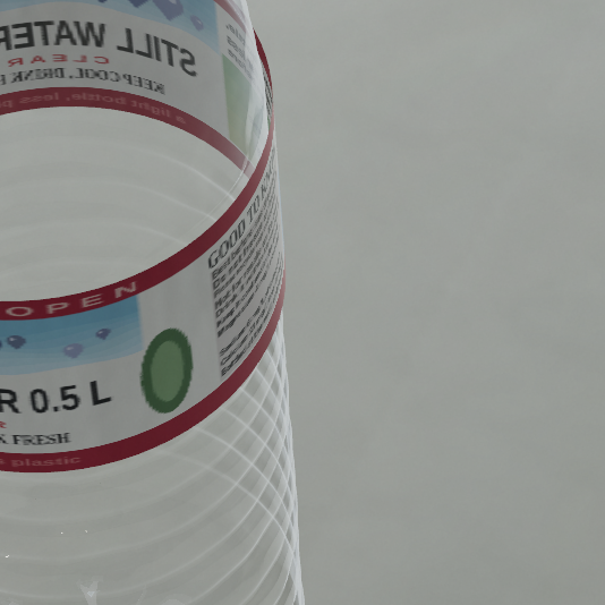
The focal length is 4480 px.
Of pixel (x=27, y=366) and pixel (x=586, y=568), the one in front from the camera's view is pixel (x=27, y=366).
Of pixel (x=52, y=419) and pixel (x=339, y=196), the one in front from the camera's view is pixel (x=52, y=419).
In camera coordinates, pixel (x=458, y=347) has a depth of 76.2 centimeters.
The direct distance between pixel (x=27, y=366) and pixel (x=586, y=568) works out to 17.9 centimeters.
Measured from the camera, pixel (x=456, y=317) is 76.6 centimeters away.
Pixel (x=382, y=36) is at a depth of 80.6 centimeters.
